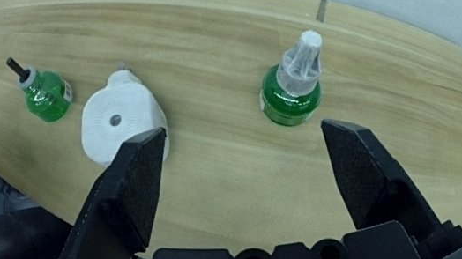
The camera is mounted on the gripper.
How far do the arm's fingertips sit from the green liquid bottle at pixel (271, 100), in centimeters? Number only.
6.3
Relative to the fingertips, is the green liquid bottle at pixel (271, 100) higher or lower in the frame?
higher
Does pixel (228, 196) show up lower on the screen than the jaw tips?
yes
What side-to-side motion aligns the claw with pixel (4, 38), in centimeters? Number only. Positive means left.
+35.8
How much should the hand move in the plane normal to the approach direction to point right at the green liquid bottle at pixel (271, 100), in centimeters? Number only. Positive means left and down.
[-2.4, +1.3]
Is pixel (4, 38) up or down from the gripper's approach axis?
up
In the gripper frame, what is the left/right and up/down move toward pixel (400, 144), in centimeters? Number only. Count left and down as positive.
[-14.5, +5.2]
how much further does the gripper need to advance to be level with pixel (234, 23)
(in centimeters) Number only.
15.8
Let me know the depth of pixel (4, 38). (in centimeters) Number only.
24.6
